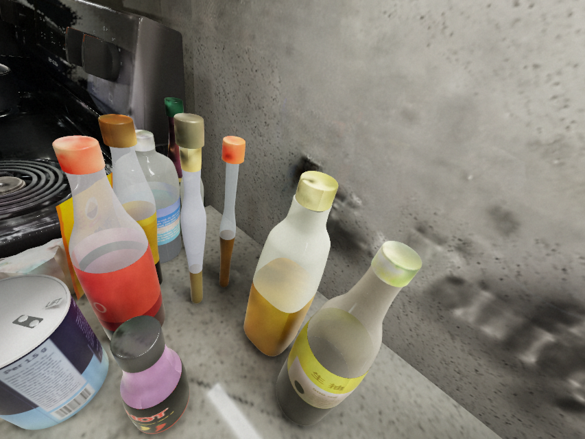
the sauce bottle at pixel 163,387 z-depth ... 19.6 centimetres
estimated depth of pixel 12,180 ... 39.1 centimetres
distance camera to pixel 206,28 ... 36.7 centimetres
range the sauce bottle at pixel 163,387 to pixel 571,77 ... 40.3 centimetres
pixel 546,379 z distance from camera ... 26.1 centimetres
depth of pixel 319,405 ... 22.5 centimetres
pixel 118,65 depth (from camera) ... 33.5 centimetres
distance between pixel 519,276 and pixel 206,28 ... 53.4 centimetres
